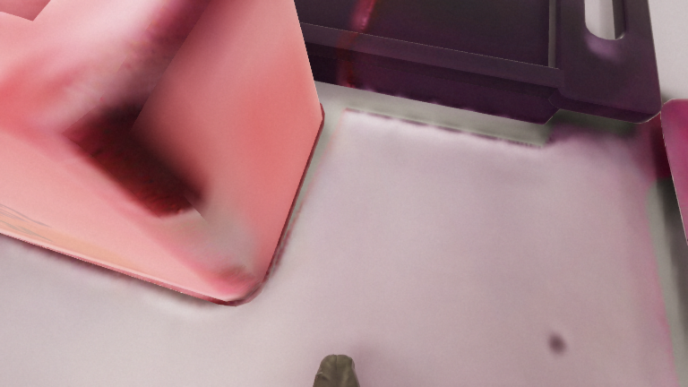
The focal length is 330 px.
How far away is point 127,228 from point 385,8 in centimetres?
13.4

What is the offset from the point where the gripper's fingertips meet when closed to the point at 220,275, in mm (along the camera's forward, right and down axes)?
(-3, -31, -27)

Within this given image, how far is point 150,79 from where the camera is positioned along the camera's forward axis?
1.88 inches

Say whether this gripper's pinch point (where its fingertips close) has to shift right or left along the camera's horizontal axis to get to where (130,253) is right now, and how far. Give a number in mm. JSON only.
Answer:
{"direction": "left", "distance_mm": 53}

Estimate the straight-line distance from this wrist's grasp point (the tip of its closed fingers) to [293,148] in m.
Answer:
0.07

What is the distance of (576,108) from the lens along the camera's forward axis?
0.409ft

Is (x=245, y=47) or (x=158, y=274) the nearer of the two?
(x=245, y=47)

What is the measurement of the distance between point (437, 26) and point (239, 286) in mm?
129

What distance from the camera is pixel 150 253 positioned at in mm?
80

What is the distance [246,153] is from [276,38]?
2.9 centimetres

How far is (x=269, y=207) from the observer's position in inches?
4.12

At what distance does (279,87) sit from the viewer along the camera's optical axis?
9.0 centimetres

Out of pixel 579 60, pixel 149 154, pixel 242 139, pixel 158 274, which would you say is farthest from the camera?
pixel 579 60

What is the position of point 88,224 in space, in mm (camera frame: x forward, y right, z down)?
(72, -55, 7)

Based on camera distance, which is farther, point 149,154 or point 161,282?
point 161,282

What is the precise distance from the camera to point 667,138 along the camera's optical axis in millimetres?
127

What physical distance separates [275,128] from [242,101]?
0.02 meters

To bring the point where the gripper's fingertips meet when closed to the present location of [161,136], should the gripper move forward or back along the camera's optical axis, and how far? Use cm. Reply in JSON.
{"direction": "back", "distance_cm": 4.1}

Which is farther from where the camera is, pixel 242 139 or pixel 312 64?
pixel 312 64

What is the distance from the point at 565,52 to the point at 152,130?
146 millimetres

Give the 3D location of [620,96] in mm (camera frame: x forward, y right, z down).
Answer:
(122, 100, -35)

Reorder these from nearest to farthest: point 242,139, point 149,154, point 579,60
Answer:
point 149,154
point 242,139
point 579,60

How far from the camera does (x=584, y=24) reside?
13.5 cm

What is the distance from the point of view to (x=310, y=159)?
0.13 meters

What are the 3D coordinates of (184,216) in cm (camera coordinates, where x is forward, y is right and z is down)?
(6.5, -3.1, 0.4)

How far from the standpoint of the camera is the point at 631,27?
134 mm

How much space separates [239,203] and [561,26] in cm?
14.2
